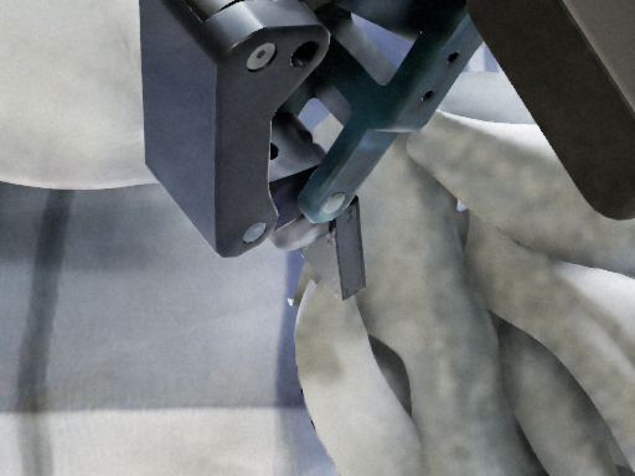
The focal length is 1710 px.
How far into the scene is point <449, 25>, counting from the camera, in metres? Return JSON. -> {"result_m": 0.306}
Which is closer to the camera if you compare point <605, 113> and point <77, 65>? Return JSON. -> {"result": "point <605, 113>"}
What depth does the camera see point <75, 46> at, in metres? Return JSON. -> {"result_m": 0.481}
